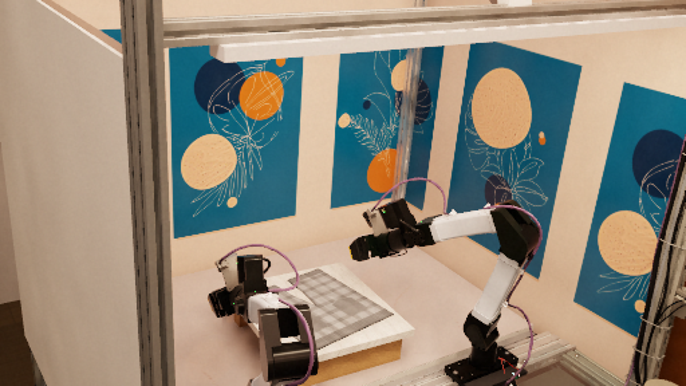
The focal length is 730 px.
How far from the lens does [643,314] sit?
1758 mm

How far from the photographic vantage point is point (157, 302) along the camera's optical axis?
0.94 meters

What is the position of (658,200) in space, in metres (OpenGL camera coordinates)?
(0.739, -0.017, -1.714)

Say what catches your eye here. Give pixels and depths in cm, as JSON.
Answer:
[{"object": "board", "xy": [375, 338], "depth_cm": 178.6}]

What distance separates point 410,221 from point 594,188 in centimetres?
47.6

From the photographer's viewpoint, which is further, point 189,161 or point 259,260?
point 189,161

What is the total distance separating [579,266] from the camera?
6.372 ft

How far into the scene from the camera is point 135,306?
1.00m

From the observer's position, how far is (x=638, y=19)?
1295mm

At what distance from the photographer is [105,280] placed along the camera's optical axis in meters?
1.13

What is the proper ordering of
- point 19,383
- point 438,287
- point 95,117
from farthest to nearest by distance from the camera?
1. point 19,383
2. point 438,287
3. point 95,117

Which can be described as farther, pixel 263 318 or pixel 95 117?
pixel 263 318

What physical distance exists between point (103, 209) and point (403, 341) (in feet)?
3.60

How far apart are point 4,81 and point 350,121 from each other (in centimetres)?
106.8

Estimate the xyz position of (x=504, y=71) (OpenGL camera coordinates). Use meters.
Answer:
(0.456, 0.343, -2.067)

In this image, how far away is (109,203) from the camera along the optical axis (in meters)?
1.03

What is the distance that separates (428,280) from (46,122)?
4.318 ft

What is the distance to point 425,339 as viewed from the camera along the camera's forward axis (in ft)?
6.47
